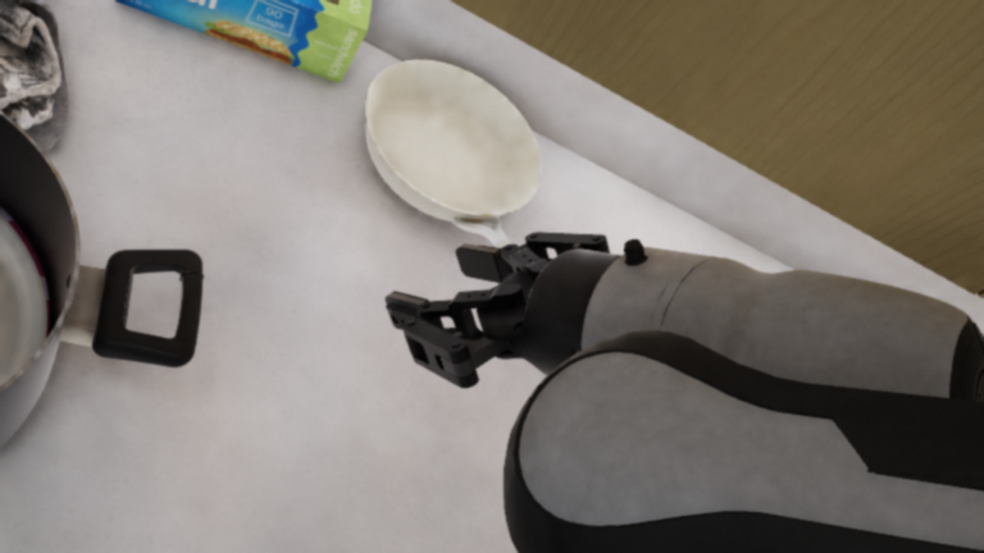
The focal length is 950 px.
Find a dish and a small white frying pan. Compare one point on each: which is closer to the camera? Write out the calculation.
Dish: at (7, 218), depth ≈ 60.4 cm
Small white frying pan: at (420, 140), depth ≈ 85.2 cm
Compare the depths: 60.4 < 85.2
Closer to the camera: dish
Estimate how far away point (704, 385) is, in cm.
32.2
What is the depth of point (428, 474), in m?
0.682
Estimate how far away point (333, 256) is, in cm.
74.3
